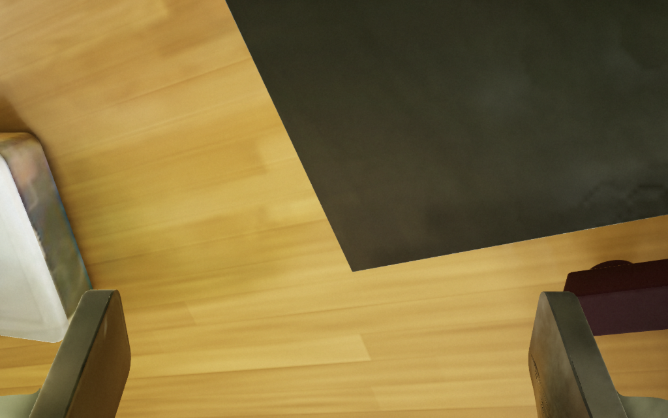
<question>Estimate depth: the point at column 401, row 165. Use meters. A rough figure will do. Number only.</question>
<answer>0.6</answer>
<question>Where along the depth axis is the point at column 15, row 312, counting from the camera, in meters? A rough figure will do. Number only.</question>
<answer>1.5</answer>
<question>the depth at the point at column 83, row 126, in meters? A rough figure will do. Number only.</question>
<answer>1.3</answer>
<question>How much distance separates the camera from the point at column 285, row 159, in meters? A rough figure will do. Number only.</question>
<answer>1.2</answer>
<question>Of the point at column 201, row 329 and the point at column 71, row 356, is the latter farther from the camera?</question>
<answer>no</answer>
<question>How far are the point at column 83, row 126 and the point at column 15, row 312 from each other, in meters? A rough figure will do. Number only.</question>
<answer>0.4</answer>
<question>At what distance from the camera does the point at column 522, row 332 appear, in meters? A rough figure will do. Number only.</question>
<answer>1.2</answer>
